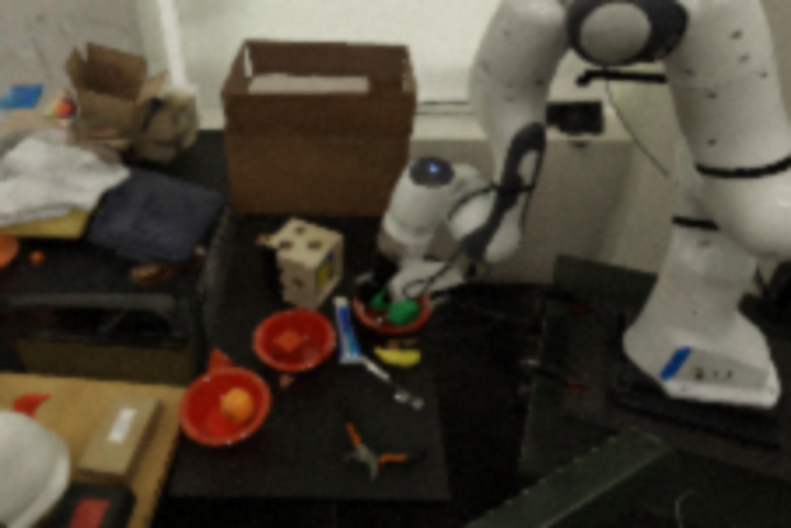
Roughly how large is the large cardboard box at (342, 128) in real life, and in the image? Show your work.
Physical size ~ 49.8 cm
Edge pixels: (224, 125), (412, 131)
Size in the image = sqrt((412 - 224)**2 + (131 - 125)**2) = 188 px
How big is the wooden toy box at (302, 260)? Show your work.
Physical size ~ 18.7 cm
Edge pixels: (290, 300), (314, 226)
Size in the image = sqrt((314 - 290)**2 + (300 - 226)**2) = 78 px
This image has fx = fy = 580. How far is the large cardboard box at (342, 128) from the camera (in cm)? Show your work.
Distance = focal length * physical size / size in the image = 580 * 49.8 / 188 = 153.6 cm
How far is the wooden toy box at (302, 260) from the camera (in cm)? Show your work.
Distance = focal length * physical size / size in the image = 580 * 18.7 / 78 = 139.1 cm
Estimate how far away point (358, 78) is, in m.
1.892
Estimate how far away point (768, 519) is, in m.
0.800
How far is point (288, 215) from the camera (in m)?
1.731
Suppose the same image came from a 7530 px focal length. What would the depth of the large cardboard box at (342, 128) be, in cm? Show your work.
Distance = focal length * physical size / size in the image = 7530 * 49.8 / 188 = 1994.6 cm
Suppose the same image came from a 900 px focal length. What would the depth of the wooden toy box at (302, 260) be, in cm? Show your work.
Distance = focal length * physical size / size in the image = 900 * 18.7 / 78 = 215.8 cm
